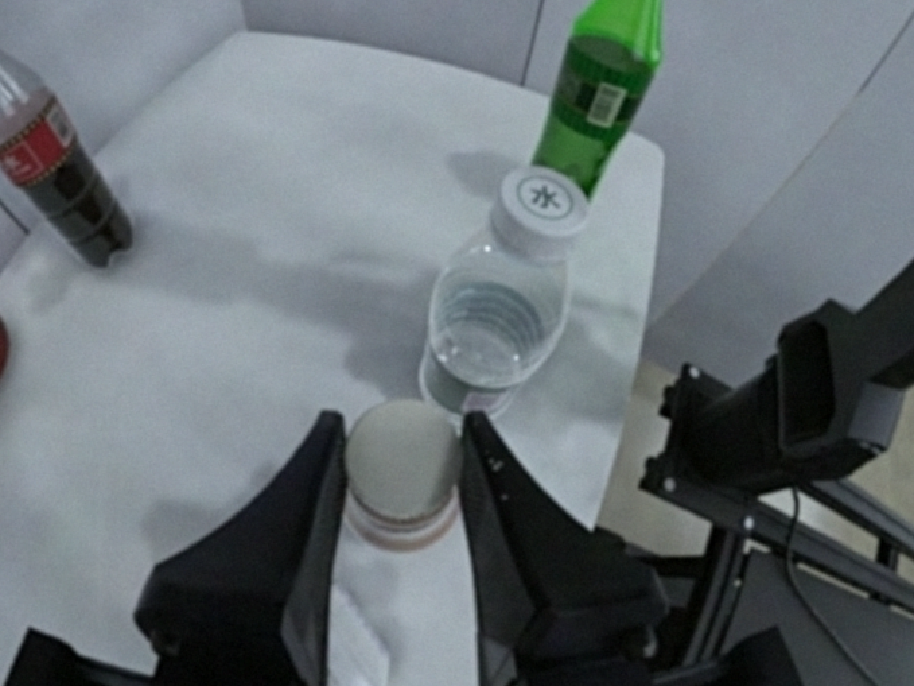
Query: Does the black wire at pixel (793,528) lie left or right of the jaws?
Result: right
Query: How much left-right adjustment before the fingers are lined up with the clear water bottle at pixel (514,301), in m?
Result: right by 0.040 m
Query: Robot, how far are your fingertips from the cola bottle at pixel (51,171), in m?
Result: 0.297 m
Query: how far left or right do the fingers have to go to be in line with the green soda bottle at pixel (582,144)
Answer in m.
Result: right by 0.124 m
